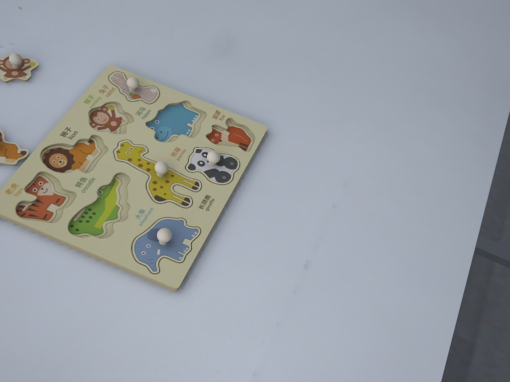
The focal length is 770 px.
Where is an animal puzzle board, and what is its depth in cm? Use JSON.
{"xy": [59, 204], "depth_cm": 66.8}
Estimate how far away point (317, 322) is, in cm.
63.9
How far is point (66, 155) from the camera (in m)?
0.707
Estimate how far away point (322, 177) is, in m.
0.753
